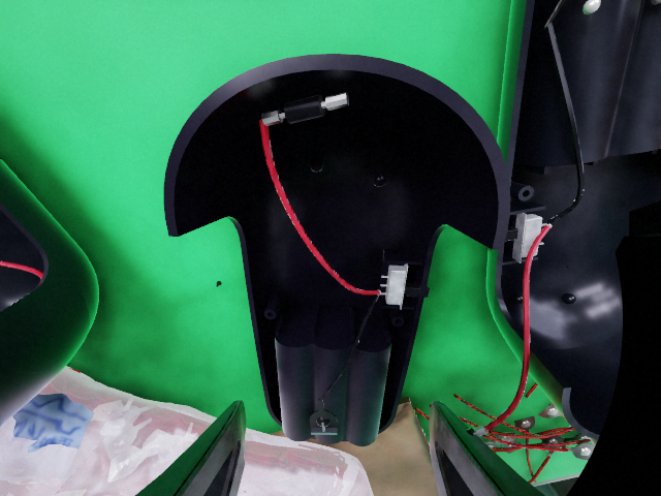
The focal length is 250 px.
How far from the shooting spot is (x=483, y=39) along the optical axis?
7.4 centimetres

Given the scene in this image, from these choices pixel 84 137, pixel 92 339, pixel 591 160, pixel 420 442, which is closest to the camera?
pixel 591 160

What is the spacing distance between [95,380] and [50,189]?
99mm

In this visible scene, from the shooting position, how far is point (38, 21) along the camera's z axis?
0.071 metres

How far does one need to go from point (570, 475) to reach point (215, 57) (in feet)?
1.008

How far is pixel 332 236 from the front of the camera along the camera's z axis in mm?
95

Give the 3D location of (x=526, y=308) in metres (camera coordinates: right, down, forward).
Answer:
(0.056, 0.017, 0.072)

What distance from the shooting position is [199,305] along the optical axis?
11.1 centimetres

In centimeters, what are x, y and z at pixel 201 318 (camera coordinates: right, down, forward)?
(-5.8, 3.2, 11.3)

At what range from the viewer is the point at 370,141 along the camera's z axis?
7.1 cm

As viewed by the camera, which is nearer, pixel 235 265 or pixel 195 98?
pixel 195 98

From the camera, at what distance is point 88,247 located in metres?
0.099

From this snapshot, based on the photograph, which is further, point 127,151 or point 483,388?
point 483,388

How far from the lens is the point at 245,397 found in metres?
0.134

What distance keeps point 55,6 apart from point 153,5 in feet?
0.090

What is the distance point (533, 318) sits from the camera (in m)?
0.101

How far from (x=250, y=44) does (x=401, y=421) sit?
179 mm
